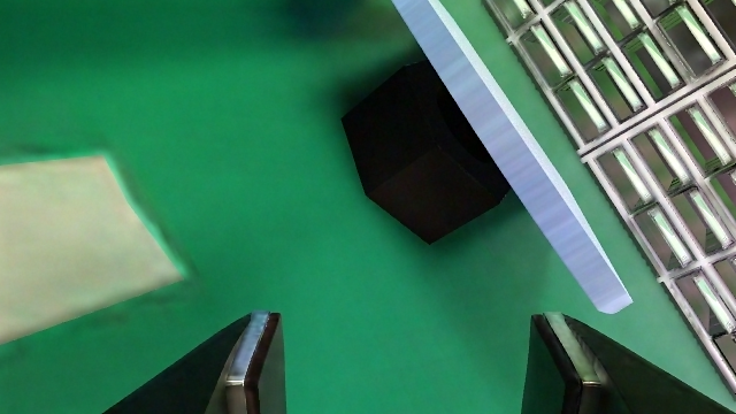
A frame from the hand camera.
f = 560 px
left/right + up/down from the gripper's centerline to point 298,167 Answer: 1.6 inches left, then 0.1 inches up
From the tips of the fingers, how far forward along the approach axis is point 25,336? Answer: 1.3 inches
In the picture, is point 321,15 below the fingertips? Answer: no
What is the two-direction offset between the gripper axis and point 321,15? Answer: 1.4 inches left, then 2.8 inches up
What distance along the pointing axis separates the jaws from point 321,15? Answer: 11.1 inches
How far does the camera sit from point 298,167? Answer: 10.2 inches
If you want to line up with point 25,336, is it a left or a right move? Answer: left
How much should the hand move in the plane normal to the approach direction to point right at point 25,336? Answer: 3.7 inches left, then 0.5 inches down
